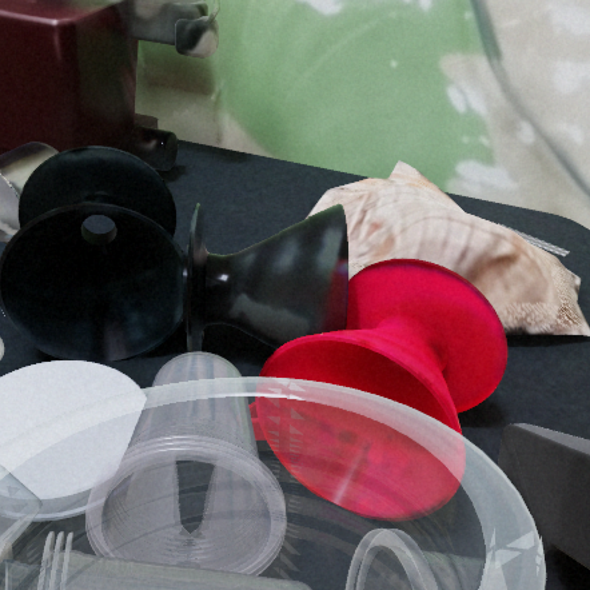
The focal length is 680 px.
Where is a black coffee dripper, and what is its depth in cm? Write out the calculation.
Pixel: (254, 279)
Edge pixels: (182, 277), (348, 277)
Size in pixels = 348 - 182 = 166 px
True size ~ 7.3 cm
Depth = focal length * true size / size in pixels = 680 * 7.3 / 166 = 29.9 cm
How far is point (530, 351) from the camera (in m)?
0.386
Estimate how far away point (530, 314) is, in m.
0.378
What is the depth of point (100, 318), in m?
0.367
